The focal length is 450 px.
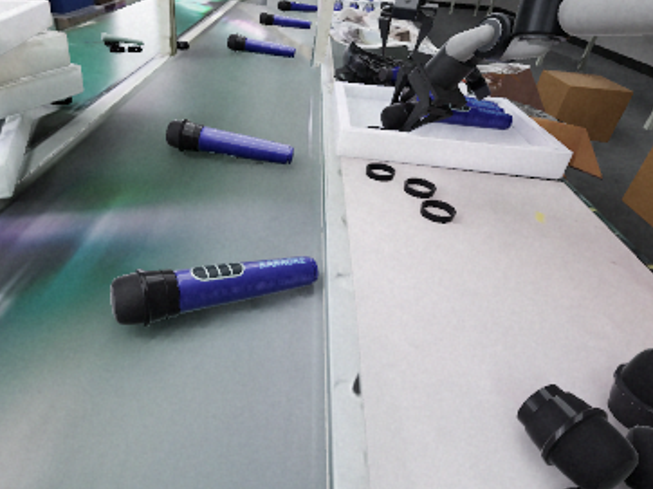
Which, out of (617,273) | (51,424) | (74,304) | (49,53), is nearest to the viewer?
(51,424)

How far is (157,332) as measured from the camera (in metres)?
0.386

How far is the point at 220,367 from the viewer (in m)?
0.371

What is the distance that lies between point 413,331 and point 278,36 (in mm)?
1394

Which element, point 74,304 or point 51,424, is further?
point 74,304

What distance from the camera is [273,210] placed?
1.926 feet

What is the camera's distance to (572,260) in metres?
0.578

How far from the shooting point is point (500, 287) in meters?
0.509

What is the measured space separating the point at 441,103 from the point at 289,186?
10.25 inches

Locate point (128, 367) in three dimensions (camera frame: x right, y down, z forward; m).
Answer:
(-0.163, 0.100, 0.352)

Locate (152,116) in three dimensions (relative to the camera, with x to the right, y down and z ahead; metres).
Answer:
(-0.330, -0.242, 0.792)

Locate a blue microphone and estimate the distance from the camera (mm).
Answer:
(170, 298), 374 mm

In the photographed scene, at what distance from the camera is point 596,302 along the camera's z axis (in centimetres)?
51.7

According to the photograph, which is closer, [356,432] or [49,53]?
[356,432]

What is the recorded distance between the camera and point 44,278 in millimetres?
411

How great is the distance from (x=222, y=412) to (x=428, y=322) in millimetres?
208

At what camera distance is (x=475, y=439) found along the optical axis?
35.3cm

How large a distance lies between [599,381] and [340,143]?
1.468ft
